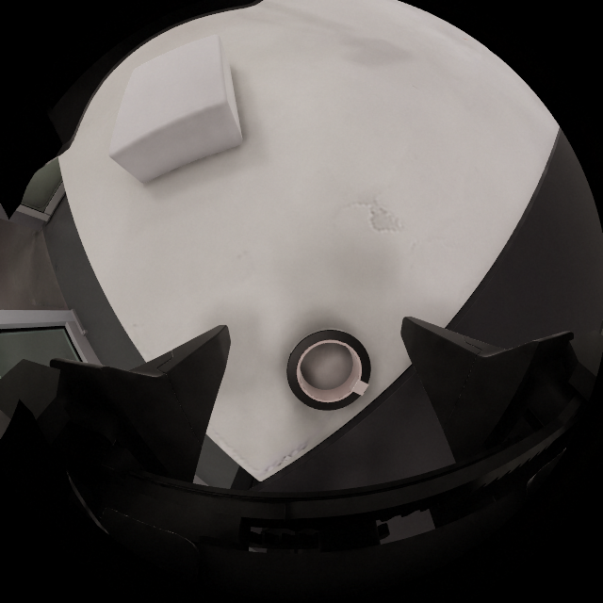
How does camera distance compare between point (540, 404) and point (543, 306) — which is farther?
point (543, 306)

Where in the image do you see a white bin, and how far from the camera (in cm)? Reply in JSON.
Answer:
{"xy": [174, 107], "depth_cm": 11.6}

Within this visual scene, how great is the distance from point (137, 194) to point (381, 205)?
219 mm

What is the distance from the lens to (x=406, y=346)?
4.16 inches

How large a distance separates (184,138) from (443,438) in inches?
12.67

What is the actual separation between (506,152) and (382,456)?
14.05 inches

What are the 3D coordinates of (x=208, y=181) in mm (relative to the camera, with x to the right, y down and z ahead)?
(-77, -100, 169)

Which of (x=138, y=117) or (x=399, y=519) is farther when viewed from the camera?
(x=399, y=519)

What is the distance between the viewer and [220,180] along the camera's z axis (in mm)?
169

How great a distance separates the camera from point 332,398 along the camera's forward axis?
146mm

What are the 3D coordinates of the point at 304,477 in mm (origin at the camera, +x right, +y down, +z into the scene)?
(3, 140, 152)

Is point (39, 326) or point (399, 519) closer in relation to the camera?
point (399, 519)

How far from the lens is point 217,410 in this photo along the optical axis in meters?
0.16

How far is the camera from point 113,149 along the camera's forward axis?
0.380 ft

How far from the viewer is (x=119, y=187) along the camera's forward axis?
0.561 ft

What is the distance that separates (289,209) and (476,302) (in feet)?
0.54

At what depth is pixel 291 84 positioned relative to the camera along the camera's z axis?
0.17m

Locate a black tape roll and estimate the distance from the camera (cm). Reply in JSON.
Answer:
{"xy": [296, 383], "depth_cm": 14.4}

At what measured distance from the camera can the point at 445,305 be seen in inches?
6.47
